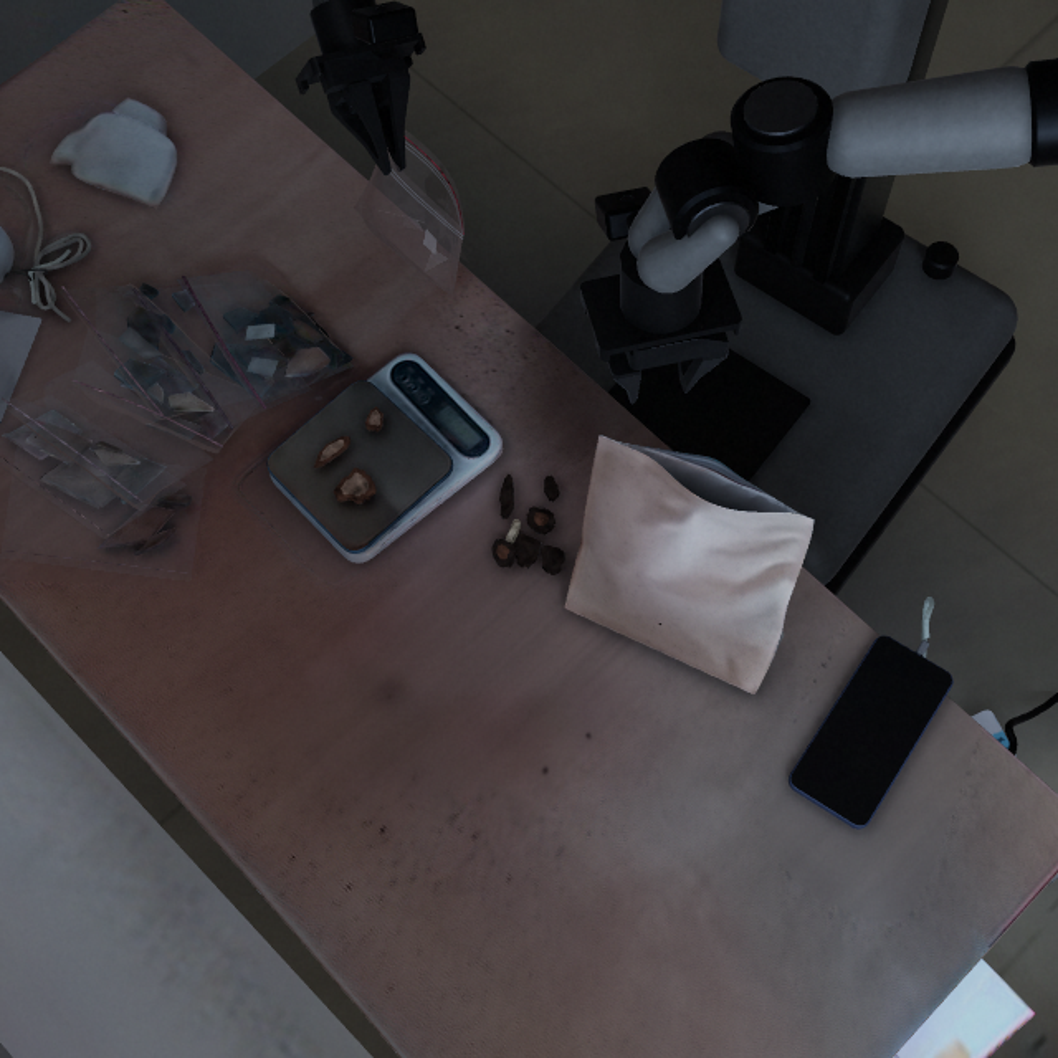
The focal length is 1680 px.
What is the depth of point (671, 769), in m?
1.382
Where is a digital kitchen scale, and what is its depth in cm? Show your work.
Location: (440, 433)
Edge pixels: (309, 520), (457, 393)
Span in pixels = √((457 - 309)² + (520 - 393)²) = 195 px
Physical span ≈ 18.2 cm
Depth = focal length · physical span / span in pixels = 1680 · 18.2 / 195 = 156.8 cm
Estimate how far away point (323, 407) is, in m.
1.528
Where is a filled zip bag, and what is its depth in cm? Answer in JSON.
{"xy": [250, 321], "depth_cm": 151.9}
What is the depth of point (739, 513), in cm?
123.0
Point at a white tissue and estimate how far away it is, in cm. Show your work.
Location: (104, 156)
Edge pixels: (80, 125), (174, 173)
Span in pixels = √((174 - 80)² + (173 - 125)²) = 106 px
Physical span ≈ 10.0 cm
Depth = focal length · physical span / span in pixels = 1680 · 10.0 / 106 = 158.5 cm
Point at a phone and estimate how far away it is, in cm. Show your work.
Location: (888, 675)
Edge pixels: (831, 708), (909, 755)
Span in pixels = √((909 - 831)² + (755 - 708)²) = 91 px
Physical span ≈ 7.3 cm
Depth = focal length · physical span / span in pixels = 1680 · 7.3 / 91 = 134.8 cm
